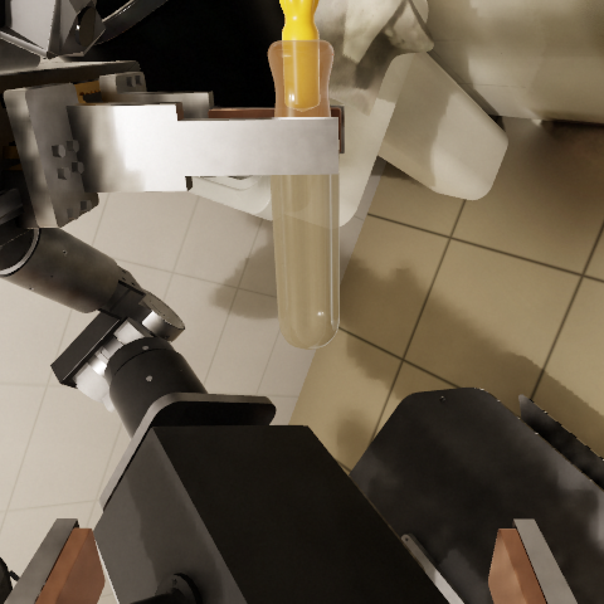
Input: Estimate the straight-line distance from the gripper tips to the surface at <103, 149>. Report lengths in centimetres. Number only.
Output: 12.8
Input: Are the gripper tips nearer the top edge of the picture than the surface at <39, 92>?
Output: no
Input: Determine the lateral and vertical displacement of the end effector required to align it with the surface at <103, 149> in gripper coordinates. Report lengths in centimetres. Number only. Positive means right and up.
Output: (-6.1, 5.7)
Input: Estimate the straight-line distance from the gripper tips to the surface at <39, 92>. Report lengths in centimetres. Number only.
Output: 13.4
